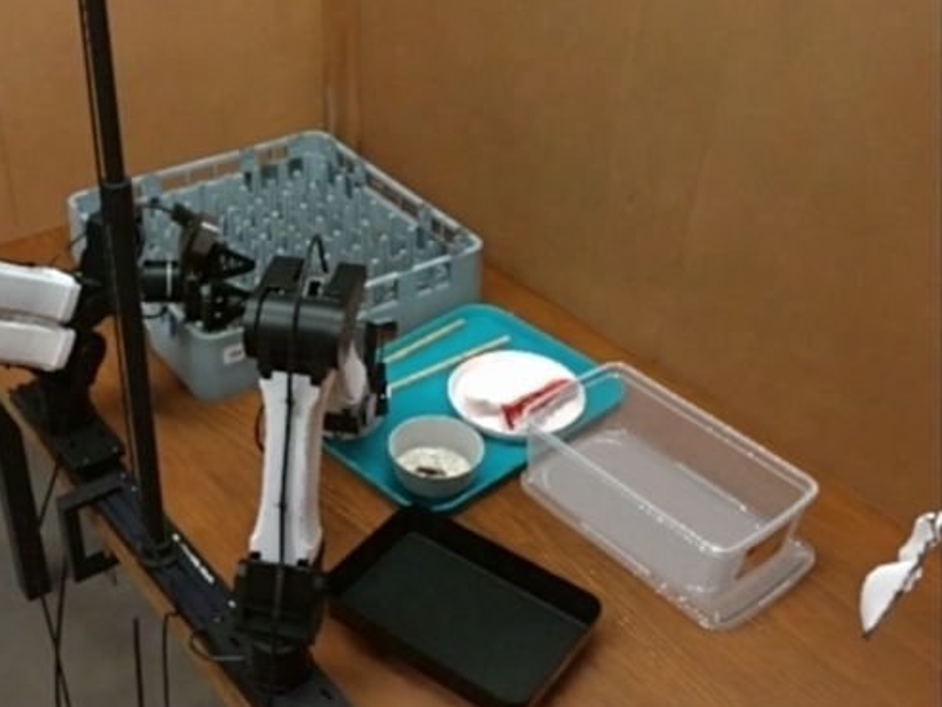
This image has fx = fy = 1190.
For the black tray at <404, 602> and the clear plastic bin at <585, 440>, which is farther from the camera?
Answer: clear plastic bin
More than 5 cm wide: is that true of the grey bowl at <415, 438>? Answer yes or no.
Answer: Yes.
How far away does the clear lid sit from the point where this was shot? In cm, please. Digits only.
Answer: 136
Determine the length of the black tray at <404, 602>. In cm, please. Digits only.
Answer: 28
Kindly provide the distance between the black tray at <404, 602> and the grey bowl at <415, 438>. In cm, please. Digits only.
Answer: 27
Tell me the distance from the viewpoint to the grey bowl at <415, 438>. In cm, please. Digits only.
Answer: 155
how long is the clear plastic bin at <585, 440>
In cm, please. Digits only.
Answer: 33
